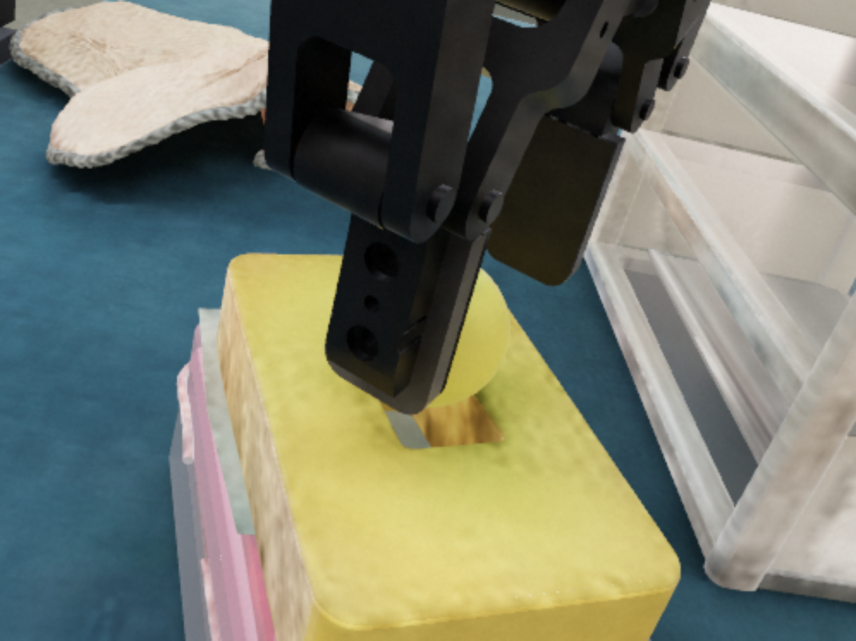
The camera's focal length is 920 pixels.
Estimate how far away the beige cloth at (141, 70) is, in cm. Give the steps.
Actual span ≈ 10.4 cm
Opposite edges: (65, 91), (262, 39)
Apparent span = √((262 - 65)² + (91 - 39)²) = 204 px
Depth = focal length × actual span / apparent span = 920 × 10.4 / 204 = 46.9 cm
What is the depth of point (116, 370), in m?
0.30
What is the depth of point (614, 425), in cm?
33.6
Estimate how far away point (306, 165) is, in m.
0.12
